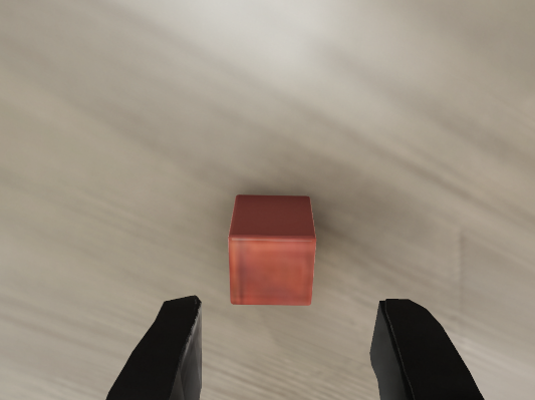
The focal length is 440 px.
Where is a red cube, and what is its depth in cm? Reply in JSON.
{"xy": [261, 253], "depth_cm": 14.5}
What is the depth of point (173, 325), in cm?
11.2
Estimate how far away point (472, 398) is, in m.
0.096
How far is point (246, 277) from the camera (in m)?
0.149
